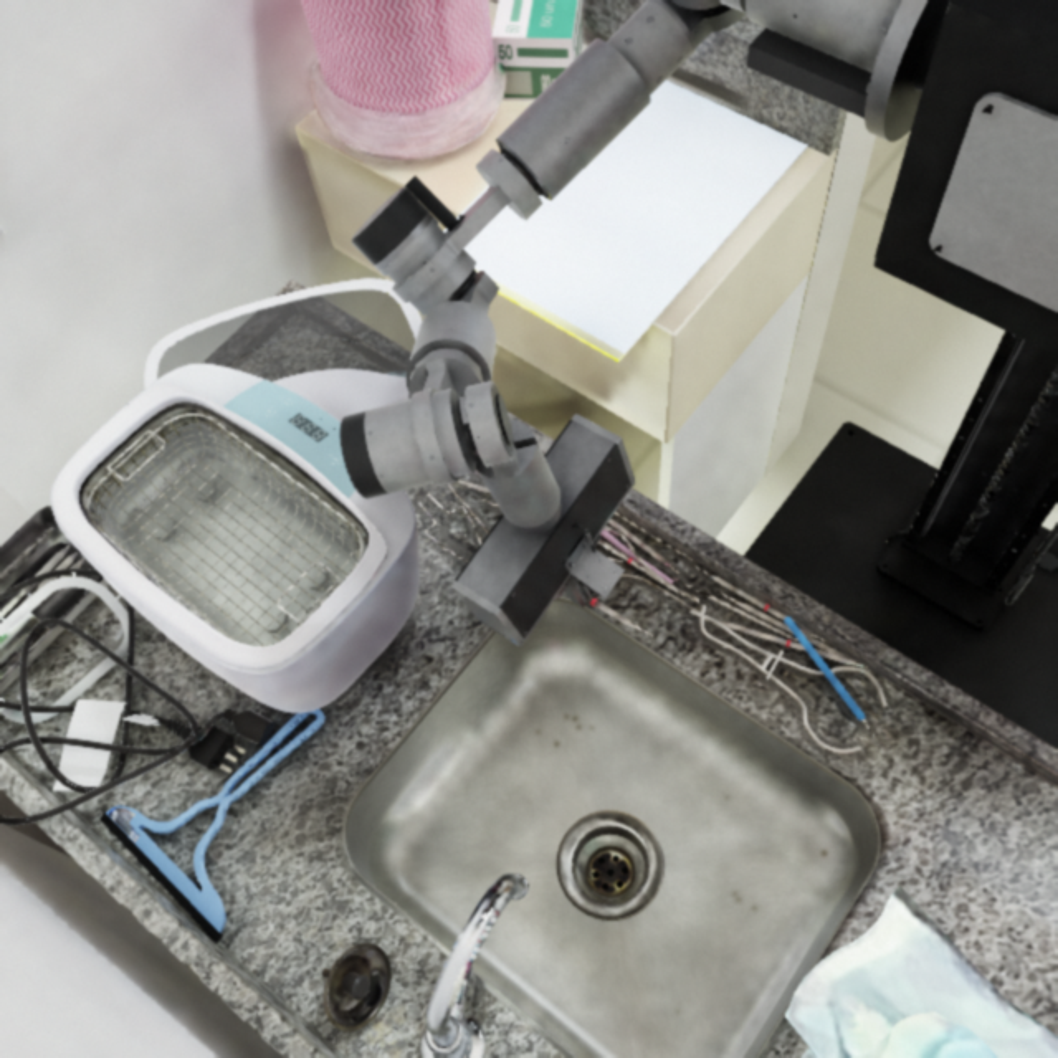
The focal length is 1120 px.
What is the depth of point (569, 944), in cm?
99.8
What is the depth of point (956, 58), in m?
0.679
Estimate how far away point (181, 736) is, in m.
0.973
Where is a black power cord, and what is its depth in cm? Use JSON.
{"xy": [141, 751], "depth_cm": 94.9}
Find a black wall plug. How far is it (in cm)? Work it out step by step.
Pixel: (209, 752)
Opposite edges: (202, 766), (232, 738)
Apparent span = √((232 - 202)² + (766 - 738)²) = 41 px
Actual span ≈ 3.5 cm
Depth = focal length · actual span / apparent span = 1120 · 3.5 / 41 = 95.6 cm
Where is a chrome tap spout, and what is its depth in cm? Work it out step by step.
Pixel: (442, 994)
Opposite edges: (432, 1036), (513, 873)
Apparent span = √((513 - 432)² + (1036 - 873)²) = 182 px
Actual span ≈ 11.3 cm
Depth = focal length · actual span / apparent span = 1120 · 11.3 / 182 = 69.5 cm
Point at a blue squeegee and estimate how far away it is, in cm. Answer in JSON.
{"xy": [149, 857], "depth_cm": 92.8}
